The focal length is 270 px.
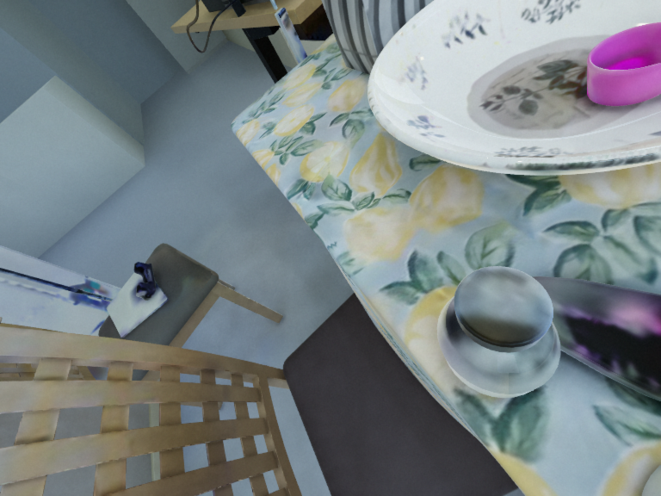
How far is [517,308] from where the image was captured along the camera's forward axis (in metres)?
0.110

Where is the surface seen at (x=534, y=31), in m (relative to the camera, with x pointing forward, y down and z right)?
(0.306, -0.249, 0.235)

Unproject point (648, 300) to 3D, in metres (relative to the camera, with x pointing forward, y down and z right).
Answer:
(0.153, 0.030, 0.183)

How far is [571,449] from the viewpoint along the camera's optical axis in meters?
0.151

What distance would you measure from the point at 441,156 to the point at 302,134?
11.52 inches

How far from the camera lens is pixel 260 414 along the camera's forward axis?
0.492m

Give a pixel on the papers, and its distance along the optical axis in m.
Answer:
[124,313], 0.921 m

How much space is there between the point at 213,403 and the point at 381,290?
1.167 feet

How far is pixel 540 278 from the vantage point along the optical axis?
18.0cm

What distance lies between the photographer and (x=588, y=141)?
0.708 ft

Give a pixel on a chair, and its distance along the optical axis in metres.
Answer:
(186, 300), 0.838 metres

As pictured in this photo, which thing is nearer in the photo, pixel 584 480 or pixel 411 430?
pixel 584 480

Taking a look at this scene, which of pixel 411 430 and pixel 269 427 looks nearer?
pixel 411 430

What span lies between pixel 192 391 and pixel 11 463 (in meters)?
0.181

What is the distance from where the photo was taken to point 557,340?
0.445 ft

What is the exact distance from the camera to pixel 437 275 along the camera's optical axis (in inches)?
9.06

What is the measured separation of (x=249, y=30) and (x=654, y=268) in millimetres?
1032

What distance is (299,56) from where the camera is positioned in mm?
676
